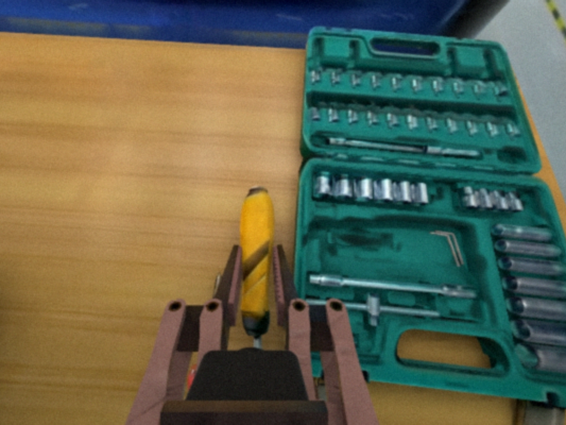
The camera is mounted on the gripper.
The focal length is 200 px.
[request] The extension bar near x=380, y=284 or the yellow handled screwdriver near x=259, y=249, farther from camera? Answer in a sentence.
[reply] Given the extension bar near x=380, y=284 and the yellow handled screwdriver near x=259, y=249, the farther one from the lens is the extension bar.
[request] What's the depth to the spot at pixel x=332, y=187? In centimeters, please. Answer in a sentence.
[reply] The spot at pixel x=332, y=187 appears at a camera distance of 20.7 cm.
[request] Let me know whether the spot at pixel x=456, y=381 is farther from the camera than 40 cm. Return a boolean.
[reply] false
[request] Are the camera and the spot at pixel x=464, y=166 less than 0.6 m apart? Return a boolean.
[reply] true
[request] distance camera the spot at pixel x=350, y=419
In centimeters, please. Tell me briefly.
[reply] The depth of the spot at pixel x=350, y=419 is 6.4 cm.
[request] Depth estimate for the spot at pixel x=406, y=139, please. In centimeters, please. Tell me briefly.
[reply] The spot at pixel x=406, y=139 sits 24.1 cm from the camera.
